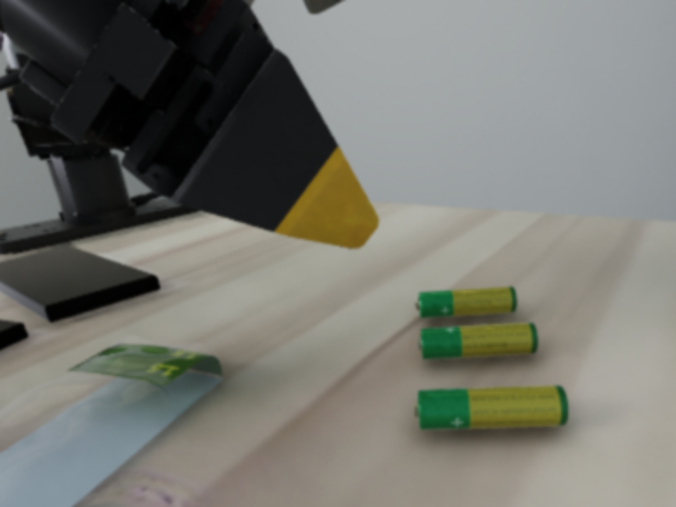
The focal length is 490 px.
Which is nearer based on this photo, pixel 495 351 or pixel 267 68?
pixel 267 68

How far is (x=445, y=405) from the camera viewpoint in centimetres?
15.2

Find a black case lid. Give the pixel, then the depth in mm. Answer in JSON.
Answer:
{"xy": [81, 291], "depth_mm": 306}

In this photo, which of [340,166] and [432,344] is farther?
[432,344]

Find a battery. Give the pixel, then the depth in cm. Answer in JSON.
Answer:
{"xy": [431, 302], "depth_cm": 23.8}

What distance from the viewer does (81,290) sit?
0.309 m

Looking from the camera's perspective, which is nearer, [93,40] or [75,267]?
[93,40]

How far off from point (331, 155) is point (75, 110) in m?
0.076

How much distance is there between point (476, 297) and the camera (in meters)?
0.236

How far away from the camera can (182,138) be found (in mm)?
181

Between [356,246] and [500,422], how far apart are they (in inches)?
3.34

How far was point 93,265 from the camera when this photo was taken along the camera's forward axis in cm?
35.9

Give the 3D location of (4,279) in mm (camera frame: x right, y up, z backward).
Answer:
(-218, -20, -345)

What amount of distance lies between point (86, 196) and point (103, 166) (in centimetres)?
3.3

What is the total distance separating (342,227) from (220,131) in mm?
51

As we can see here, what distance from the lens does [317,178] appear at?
0.554 ft

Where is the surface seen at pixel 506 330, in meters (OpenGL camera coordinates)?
(0.071, -0.033, -0.196)

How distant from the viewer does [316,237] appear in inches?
7.05

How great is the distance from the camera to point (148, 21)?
0.525ft
